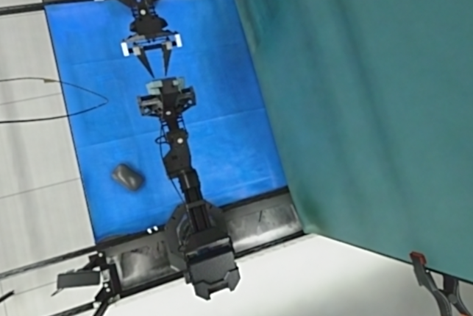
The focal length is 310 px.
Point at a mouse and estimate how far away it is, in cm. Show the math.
Position in the image: (126, 174)
Opposite edges: (115, 168), (140, 186)
Span in the image = √((140 - 115)² + (186 - 168)²) = 31 px
Actual span ≈ 10.4 cm
Depth = focal length · actual span / span in the image = 310 · 10.4 / 31 = 104.0 cm
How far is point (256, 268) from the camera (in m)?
1.635
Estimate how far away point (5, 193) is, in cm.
162.0
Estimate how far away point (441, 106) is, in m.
0.500
